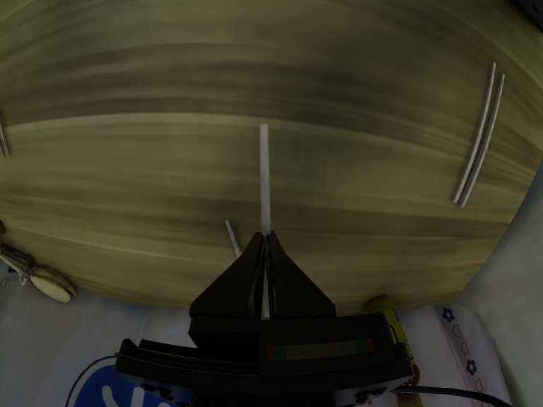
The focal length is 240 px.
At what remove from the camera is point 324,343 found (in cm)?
6.5

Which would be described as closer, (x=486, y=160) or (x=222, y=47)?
(x=222, y=47)

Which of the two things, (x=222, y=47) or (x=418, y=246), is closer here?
(x=222, y=47)

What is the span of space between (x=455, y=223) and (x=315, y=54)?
0.272 metres

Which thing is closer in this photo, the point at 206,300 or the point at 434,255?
the point at 206,300

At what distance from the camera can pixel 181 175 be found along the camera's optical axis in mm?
206

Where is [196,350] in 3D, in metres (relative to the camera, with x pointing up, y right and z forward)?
(-0.057, -0.029, 0.077)

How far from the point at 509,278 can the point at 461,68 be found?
35.8cm

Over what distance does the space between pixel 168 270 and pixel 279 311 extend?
0.245 meters

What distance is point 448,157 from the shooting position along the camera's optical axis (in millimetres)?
202

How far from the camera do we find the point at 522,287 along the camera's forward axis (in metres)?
0.219

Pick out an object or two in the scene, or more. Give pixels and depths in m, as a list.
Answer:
- utensil (56, 290): 0.269 m

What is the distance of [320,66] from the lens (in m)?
0.159

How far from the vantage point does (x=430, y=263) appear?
29.3 centimetres

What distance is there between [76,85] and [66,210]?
0.157 m

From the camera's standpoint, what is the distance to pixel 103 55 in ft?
0.457

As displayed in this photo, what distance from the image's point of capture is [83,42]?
0.421 feet

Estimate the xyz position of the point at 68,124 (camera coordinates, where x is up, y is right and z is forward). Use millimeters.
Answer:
(78, -200, 167)
